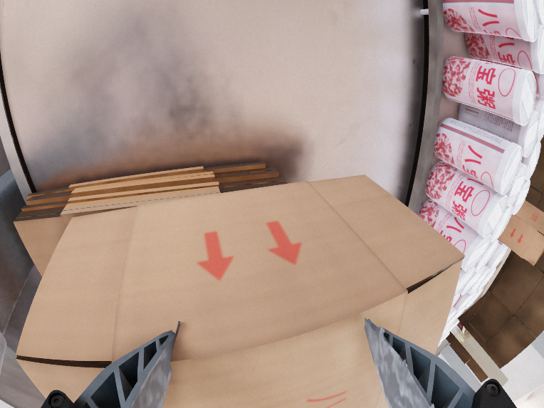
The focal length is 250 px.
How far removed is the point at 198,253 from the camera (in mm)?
137

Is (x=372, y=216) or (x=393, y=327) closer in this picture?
(x=393, y=327)

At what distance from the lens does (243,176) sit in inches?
9.11

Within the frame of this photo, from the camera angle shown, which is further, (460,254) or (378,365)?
(460,254)

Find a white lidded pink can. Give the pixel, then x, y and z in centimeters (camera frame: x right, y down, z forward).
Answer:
(508,85), at (25.4, -12.0, 16.2)

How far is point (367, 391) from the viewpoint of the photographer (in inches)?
5.01

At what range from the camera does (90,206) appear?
0.562 feet

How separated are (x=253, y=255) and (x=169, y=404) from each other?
93mm

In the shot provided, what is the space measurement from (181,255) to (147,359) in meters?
0.067

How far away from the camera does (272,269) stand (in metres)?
0.129

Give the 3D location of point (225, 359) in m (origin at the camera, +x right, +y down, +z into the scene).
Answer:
(-0.019, 0.064, 0.088)

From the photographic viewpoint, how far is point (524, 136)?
0.191 meters

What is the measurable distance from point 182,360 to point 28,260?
34.0 cm

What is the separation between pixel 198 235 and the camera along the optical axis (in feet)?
0.494

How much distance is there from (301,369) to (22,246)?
1.241 ft

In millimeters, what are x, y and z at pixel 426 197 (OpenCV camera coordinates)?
(249, -7, 354)

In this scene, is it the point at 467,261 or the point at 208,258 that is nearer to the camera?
the point at 208,258

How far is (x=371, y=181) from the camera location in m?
0.218
